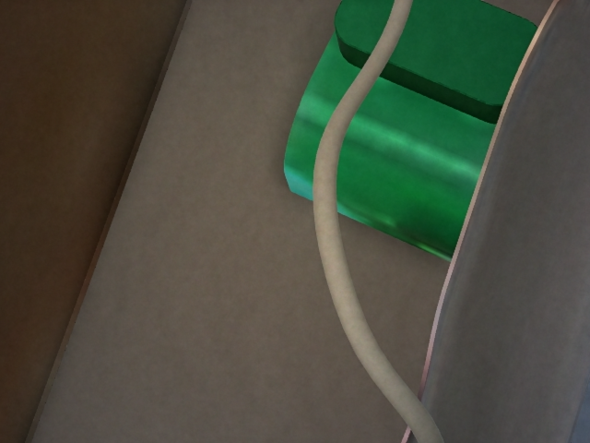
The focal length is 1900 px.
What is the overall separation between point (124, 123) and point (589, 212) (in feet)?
0.671

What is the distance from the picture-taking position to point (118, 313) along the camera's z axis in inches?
22.95

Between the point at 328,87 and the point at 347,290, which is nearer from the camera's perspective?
the point at 347,290

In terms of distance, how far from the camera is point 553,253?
0.401 m

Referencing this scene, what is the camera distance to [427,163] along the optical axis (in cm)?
54.6

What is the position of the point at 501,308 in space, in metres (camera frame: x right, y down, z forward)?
(0.040, 0.017, 0.371)

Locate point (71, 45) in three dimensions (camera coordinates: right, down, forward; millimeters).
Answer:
(-64, -50, 542)

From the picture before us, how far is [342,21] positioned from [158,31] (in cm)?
7.9

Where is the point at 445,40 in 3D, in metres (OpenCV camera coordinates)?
(0.042, -0.051, 0.536)

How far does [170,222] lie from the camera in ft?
1.933

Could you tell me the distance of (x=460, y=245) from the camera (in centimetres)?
31.7

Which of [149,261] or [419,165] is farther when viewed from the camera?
[149,261]

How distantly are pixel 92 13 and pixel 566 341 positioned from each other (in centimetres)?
18.3

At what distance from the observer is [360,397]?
0.568 meters

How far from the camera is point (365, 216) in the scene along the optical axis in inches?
22.52

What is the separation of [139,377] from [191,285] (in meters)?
0.032

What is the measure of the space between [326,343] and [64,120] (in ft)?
0.340

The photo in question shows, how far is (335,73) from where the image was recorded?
0.554 m

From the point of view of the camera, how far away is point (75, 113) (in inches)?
21.83

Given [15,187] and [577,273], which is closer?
[577,273]

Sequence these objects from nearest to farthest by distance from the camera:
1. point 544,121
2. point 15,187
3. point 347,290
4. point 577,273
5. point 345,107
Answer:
point 347,290, point 345,107, point 544,121, point 577,273, point 15,187

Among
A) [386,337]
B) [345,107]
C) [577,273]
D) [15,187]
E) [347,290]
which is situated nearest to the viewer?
[347,290]

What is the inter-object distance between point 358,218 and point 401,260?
0.018 metres
